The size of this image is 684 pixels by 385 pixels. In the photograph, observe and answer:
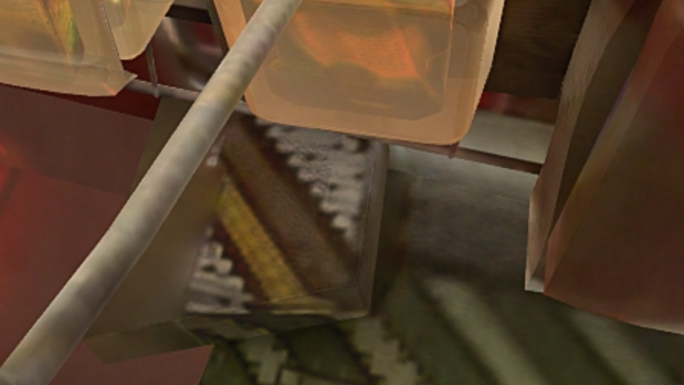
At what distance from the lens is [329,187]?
37.6 centimetres

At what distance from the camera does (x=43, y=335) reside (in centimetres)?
8.2

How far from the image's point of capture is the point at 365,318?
0.390 metres

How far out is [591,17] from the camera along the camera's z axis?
0.207 meters

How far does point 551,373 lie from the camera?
0.387 metres

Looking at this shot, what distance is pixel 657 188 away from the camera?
0.624 feet

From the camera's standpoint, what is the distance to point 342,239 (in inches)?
14.32

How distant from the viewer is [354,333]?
38.8 centimetres

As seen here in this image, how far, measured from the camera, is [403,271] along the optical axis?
1.310ft
